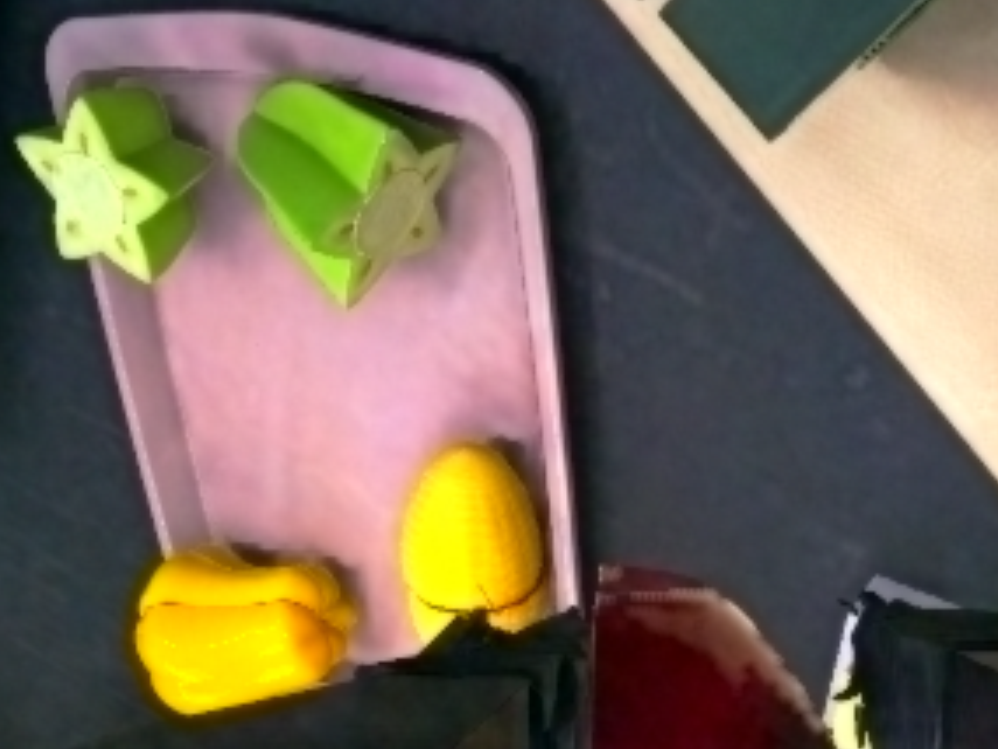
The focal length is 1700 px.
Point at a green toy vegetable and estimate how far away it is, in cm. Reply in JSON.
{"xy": [330, 166], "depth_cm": 39.5}
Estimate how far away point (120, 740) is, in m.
0.09
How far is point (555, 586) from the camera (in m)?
0.47
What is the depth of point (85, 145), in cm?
42.5
